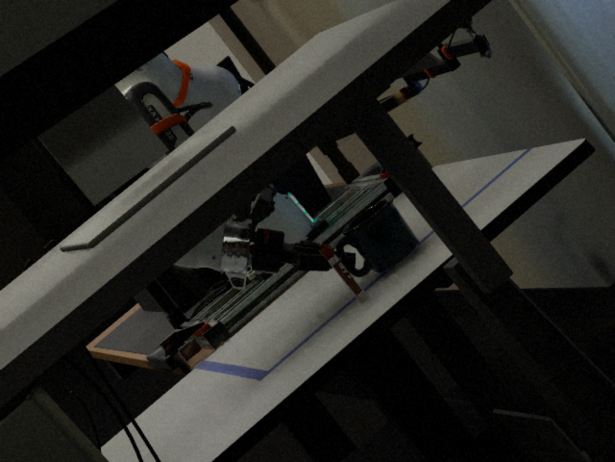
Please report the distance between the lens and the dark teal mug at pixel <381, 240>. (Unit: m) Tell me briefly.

Roughly 3.67 meters from the viewpoint.

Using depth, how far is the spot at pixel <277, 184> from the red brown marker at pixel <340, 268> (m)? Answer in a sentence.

They're about 0.87 meters apart.

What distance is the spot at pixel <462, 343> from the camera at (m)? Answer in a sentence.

The depth is 3.83 meters.

